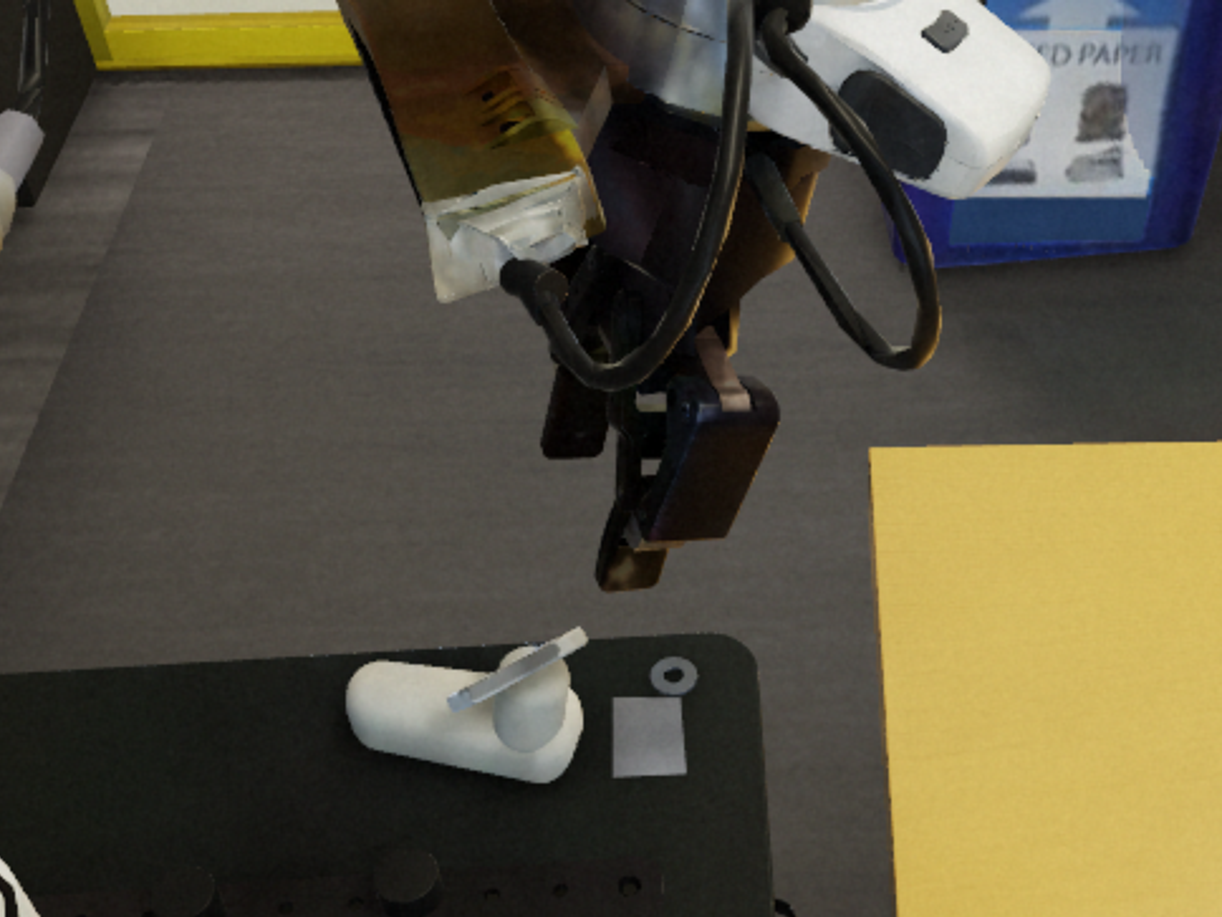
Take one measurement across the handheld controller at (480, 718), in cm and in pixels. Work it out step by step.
Physical size ≈ 9.2 cm
Edges: (358, 740), (578, 702)
Size in pixels = √((578 − 358)² + (740 − 702)²) = 223 px
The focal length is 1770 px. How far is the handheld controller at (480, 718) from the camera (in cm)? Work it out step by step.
Depth = focal length × physical size ÷ size in pixels = 1770 × 9.2 ÷ 223 = 73.0 cm
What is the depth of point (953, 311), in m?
2.460
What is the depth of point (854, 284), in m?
2.508
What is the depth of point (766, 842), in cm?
67.8
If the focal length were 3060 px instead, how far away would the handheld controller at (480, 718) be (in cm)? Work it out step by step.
Depth = focal length × physical size ÷ size in pixels = 3060 × 9.2 ÷ 223 = 126.2 cm
